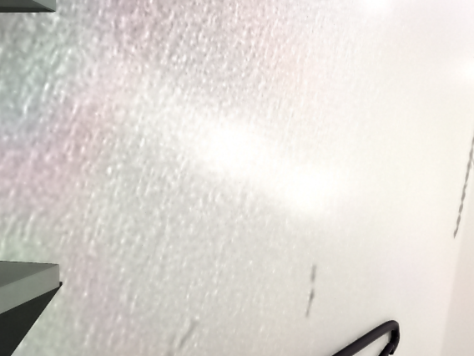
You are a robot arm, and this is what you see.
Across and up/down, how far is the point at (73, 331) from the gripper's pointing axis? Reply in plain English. In the tool frame, pointing the fingers straight at the point at (73, 331) calls for a shift of 7.9 centimeters to the left and 11.4 centimeters down.
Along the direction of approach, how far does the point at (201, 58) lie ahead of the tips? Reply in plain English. It's 26.6 centimeters.
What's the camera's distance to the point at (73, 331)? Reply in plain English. The camera is 34.8 centimeters from the point at (73, 331).
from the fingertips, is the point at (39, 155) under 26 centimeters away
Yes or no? Yes.
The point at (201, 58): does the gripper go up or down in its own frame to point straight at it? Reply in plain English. In the gripper frame, the vertical direction toward the point at (201, 58) is up.
